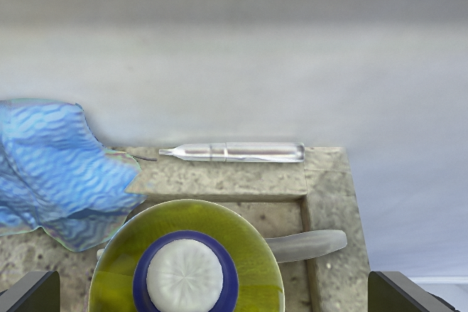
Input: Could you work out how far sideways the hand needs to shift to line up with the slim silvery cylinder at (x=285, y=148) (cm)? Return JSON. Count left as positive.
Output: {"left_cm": -6.1}
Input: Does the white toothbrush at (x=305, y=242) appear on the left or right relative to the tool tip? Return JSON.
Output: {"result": "right"}
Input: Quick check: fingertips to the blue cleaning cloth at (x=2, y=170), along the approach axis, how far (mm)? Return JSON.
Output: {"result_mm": 157}
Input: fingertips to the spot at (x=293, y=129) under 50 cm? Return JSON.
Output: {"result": true}
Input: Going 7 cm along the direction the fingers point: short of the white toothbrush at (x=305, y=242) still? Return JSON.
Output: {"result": true}
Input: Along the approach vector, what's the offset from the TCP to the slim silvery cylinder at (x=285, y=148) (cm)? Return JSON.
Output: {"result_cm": 18.7}
